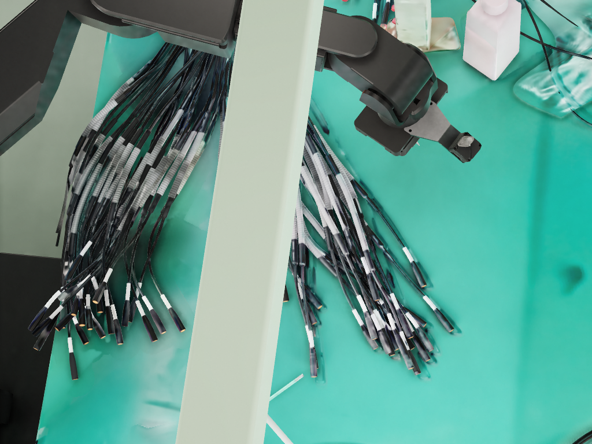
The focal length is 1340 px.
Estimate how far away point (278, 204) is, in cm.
71.1
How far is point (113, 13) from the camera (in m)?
1.416
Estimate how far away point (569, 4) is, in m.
1.686
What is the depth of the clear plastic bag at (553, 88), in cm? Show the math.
True size ≈ 8.1 cm
Edge pixels: (545, 111), (568, 53)
Size in the image = √((568 − 545)² + (111 − 53)²) = 62 px
Depth = focal length × true size / size in the image = 1340 × 8.1 / 62 = 175.1 cm
